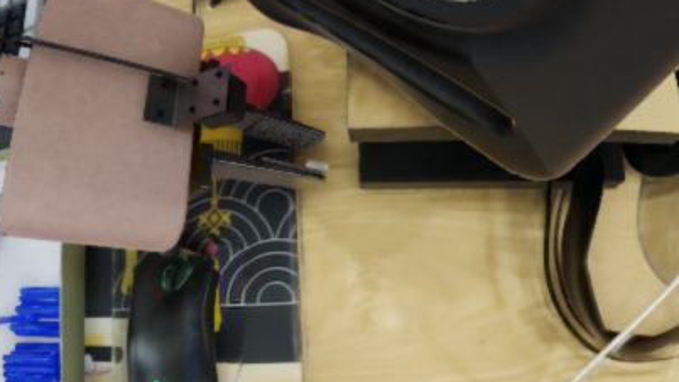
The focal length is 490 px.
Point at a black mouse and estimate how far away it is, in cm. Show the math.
Pixel: (176, 289)
Edges: (127, 337), (214, 337)
Apparent size = 214 − 127 = 87 px
Physical size ≈ 5.9 cm
Depth = focal length × physical size ÷ apparent size = 490 × 5.9 ÷ 87 = 33.2 cm
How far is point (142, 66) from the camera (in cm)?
23.5
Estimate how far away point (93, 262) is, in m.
0.361
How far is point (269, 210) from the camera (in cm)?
34.5
